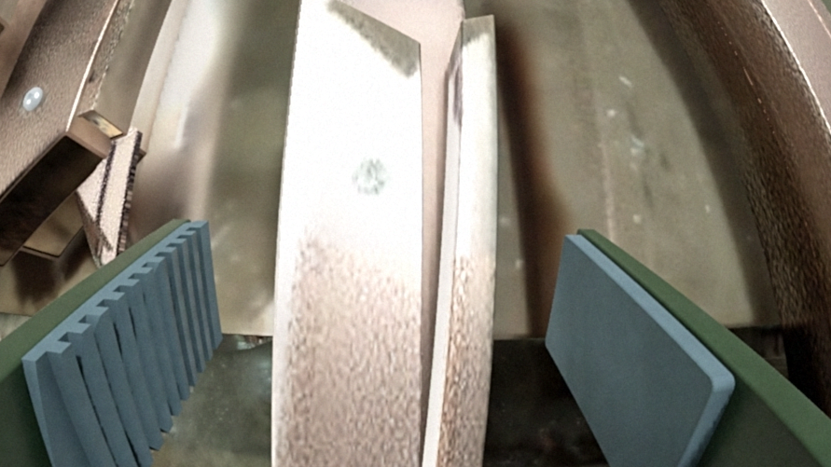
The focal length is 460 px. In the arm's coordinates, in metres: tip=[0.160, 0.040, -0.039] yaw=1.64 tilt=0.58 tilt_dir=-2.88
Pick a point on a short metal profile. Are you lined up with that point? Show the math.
Short metal profile: pixel (366, 214)
Spot straight below the gripper: (387, 294)
Error right in the picture ≈ -0.005 m
Error up in the picture ≈ 0.015 m
Picture right, in the arm's axes = (cos(yaw), sin(yaw)) = (cos(1.64), sin(1.64)) = (-0.069, 0.998)
Picture up, in the arm's axes = (-sin(yaw), cos(yaw)) = (-0.998, -0.069)
Move = error right * picture right + error up * picture up = -0.005 * (-0.069, 0.998) + 0.015 * (-0.998, -0.069) = (-0.015, -0.006) m
Goal = tip + move = (0.160, 0.040) + (-0.015, -0.006) = (0.145, 0.034) m
Length of the move = sqrt((-0.015)^2 + (-0.006)^2) = 0.016 m
Lined up (within 0.02 m)? 0.016 < 0.02, so yes
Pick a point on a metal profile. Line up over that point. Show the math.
Metal profile: pixel (151, 22)
Spot straight below the gripper: (387, 294)
Error right in the picture ≈ -0.088 m
Error up in the picture ≈ 0.095 m
Picture right, in the arm's axes = (cos(yaw), sin(yaw)) = (cos(1.64), sin(1.64)) = (-0.069, 0.998)
Picture up, in the arm's axes = (-sin(yaw), cos(yaw)) = (-0.998, -0.069)
Move = error right * picture right + error up * picture up = -0.088 * (-0.069, 0.998) + 0.095 * (-0.998, -0.069) = (-0.089, -0.094) m
Goal = tip + move = (0.160, 0.040) + (-0.089, -0.094) = (0.071, -0.054) m
Length of the move = sqrt((-0.089)^2 + (-0.094)^2) = 0.129 m
Lined up before moving (within 0.02 m)? 0.129 >= 0.02, so no
